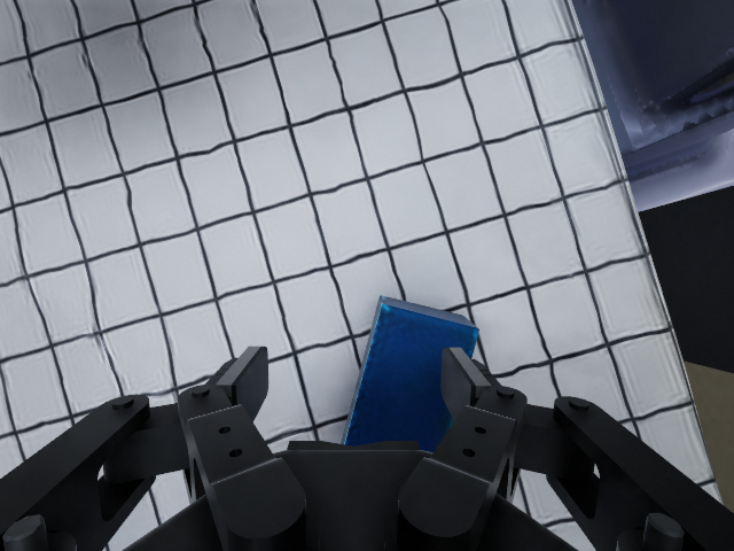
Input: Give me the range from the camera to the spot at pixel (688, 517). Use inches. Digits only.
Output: 2.4
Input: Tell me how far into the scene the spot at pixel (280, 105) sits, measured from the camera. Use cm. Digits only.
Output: 22.6
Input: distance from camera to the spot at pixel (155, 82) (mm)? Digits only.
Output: 228
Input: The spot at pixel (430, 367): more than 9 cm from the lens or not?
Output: Yes
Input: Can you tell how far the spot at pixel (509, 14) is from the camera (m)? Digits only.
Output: 0.223
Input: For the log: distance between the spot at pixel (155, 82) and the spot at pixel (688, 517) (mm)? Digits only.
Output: 307
